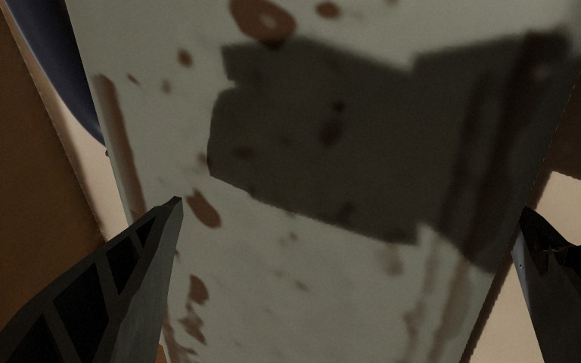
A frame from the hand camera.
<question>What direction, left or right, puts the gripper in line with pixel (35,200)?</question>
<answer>Left.</answer>
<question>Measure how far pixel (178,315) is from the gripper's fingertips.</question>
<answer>~89 millimetres.</answer>
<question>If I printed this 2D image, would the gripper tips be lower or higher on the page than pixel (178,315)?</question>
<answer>Higher.</answer>
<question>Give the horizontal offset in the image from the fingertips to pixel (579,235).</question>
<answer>Right 54 millimetres.</answer>
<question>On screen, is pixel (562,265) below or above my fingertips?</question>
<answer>Below.</answer>
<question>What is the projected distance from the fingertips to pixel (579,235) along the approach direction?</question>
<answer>~11 millimetres.</answer>
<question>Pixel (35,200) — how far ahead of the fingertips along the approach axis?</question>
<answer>~93 millimetres.</answer>
